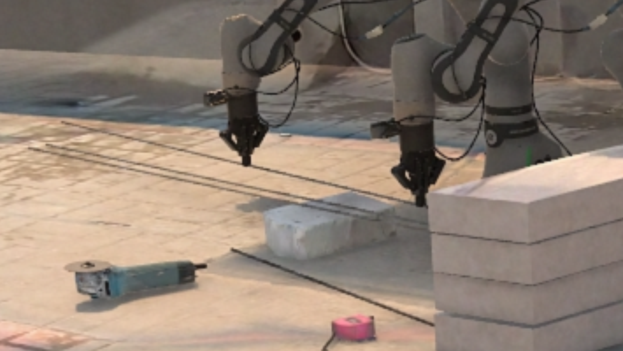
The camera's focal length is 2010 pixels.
Query: Is the teal angle grinder at 90,276 out past 9 meters from the camera? Reply YES or NO.
Result: NO
Query: From this vantage point, how far off is the pink tape measure at 353,327 in m? Reply in plain English.
Result: The range from the camera to the pink tape measure at 353,327 is 3.74 meters.
Query: Please verify whether the lens is less than 2 meters from the light grey block at 299,227. Reply YES or NO.
Result: NO
Query: need distance the teal angle grinder at 90,276 to the pink tape measure at 353,327
In m, please. Reply in plain English.
Result: The segment joining the teal angle grinder at 90,276 and the pink tape measure at 353,327 has a length of 0.65 meters.
Query: Looking at this photo, is the point at 504,20 or the point at 446,246 farther from where the picture was taken? Reply in plain English.
Result: Out of the point at 504,20 and the point at 446,246, the one further from the camera is the point at 504,20.
Query: Give the depth of the point at 444,93 relative to the camera. In m, please. Reply in plain English.
Result: The point at 444,93 is at a depth of 4.13 meters.
Query: What's the camera depth reading for the point at 494,192 in m? Reply in plain English.
Result: The estimated depth of the point at 494,192 from the camera is 3.52 meters.
Query: Which is nearer to us in this shot, the point at 95,276 or the point at 541,190? Reply in plain English.
Result: Looking at the point at 95,276 and the point at 541,190, the camera sits closer to the point at 541,190.
